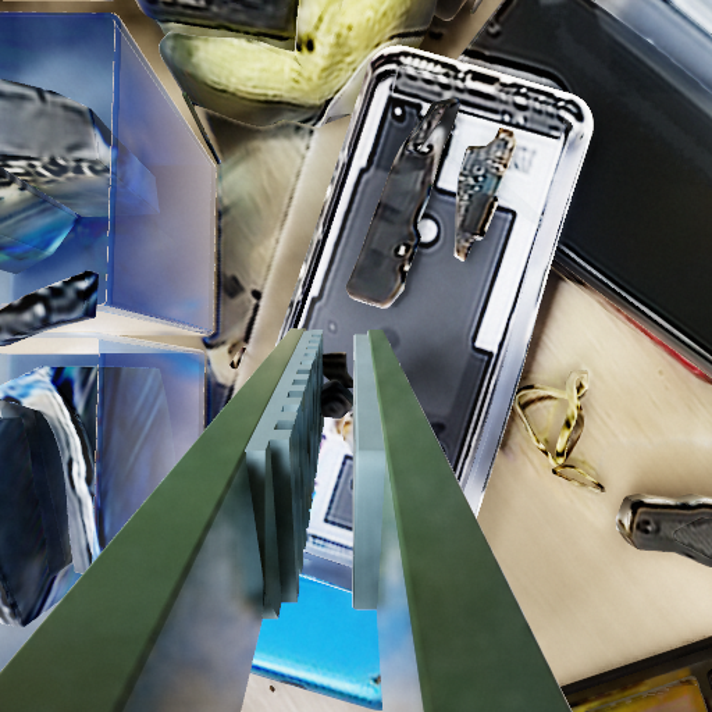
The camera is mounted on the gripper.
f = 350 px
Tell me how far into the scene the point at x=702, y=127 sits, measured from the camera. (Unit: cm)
12.4 cm
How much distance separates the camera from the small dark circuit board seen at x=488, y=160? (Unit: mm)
115 mm
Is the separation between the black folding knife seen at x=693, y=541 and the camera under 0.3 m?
yes
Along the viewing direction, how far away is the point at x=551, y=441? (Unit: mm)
132 mm
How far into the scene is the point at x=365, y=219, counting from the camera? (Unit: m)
0.119 m
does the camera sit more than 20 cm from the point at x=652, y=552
no
